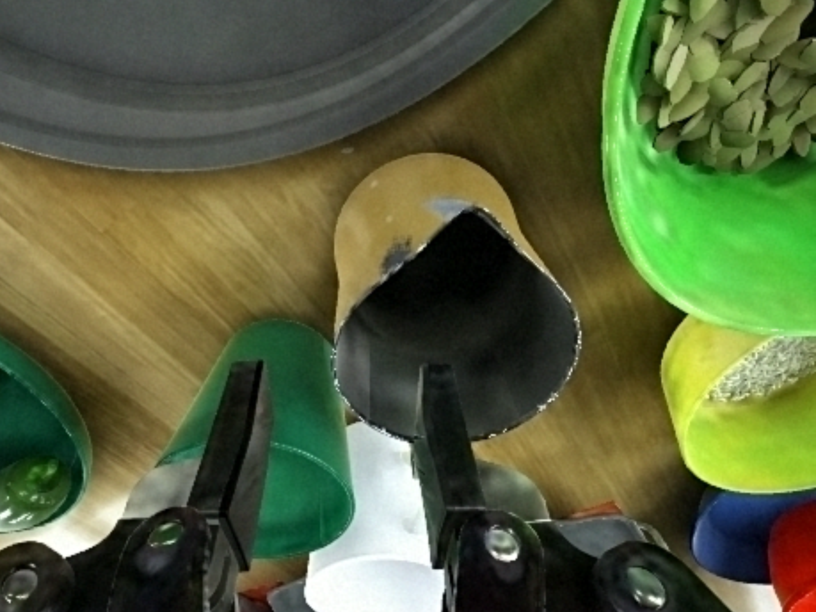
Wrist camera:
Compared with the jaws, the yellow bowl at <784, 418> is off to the right.
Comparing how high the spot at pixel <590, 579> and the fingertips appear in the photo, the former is lower.
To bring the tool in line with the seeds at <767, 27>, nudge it right.
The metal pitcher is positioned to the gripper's right.
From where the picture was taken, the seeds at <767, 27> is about 0.133 m away.
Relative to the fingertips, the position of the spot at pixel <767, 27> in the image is higher.
